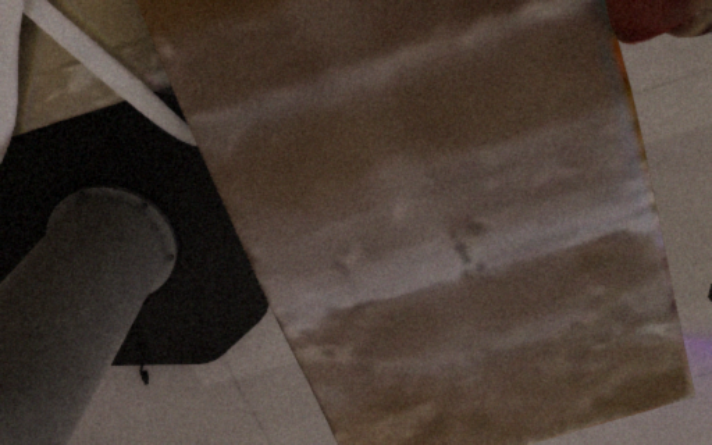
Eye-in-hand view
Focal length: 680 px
The spot at pixel (180, 70) — depth?
around 21.1cm
The spot at pixel (487, 223) — depth?
around 23.8cm
The spot at pixel (359, 360) — depth?
around 26.3cm
The spot at pixel (499, 385) — depth?
around 27.2cm
The spot at pixel (544, 284) — depth?
around 25.1cm
The spot at pixel (262, 219) — depth?
around 23.4cm
camera to the spot at pixel (15, 333) distance pls
around 76.6cm
Length of the straight line joining the spot at pixel (487, 223) and the spot at pixel (544, 284)?
around 3.5cm
